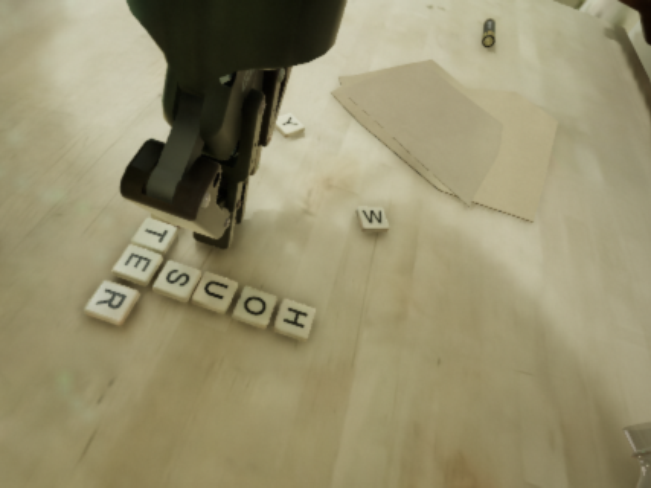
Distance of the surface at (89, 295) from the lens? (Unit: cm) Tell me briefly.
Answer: That's 20.7 centimetres.
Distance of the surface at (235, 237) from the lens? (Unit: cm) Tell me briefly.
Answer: That's 25.0 centimetres.
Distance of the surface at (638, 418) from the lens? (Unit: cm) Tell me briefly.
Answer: That's 24.6 centimetres.
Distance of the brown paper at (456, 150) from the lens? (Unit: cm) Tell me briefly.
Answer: That's 35.3 centimetres.
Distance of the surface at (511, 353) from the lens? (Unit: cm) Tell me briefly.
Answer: That's 25.1 centimetres.
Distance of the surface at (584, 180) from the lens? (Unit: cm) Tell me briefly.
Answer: That's 37.9 centimetres.
